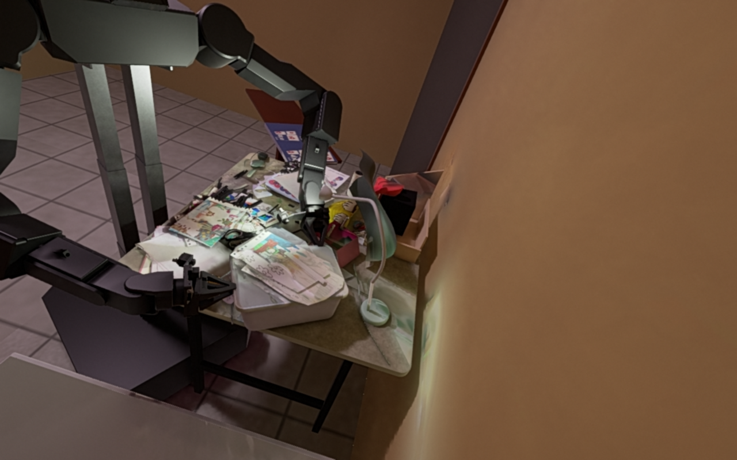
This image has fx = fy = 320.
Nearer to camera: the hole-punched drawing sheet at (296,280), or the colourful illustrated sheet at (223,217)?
The hole-punched drawing sheet.

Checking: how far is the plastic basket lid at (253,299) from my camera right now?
0.716 meters.

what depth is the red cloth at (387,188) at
1.128 meters.

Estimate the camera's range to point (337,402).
1.489 meters.

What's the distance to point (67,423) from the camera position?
0.508 meters.

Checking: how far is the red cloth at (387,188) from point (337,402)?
1.029 meters.

